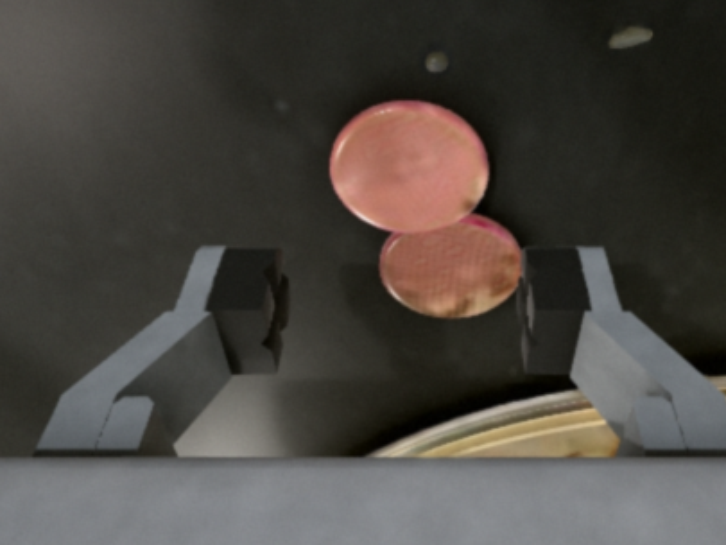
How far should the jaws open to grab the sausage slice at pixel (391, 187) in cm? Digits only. 3.3
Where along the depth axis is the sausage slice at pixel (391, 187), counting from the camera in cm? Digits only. 14.8
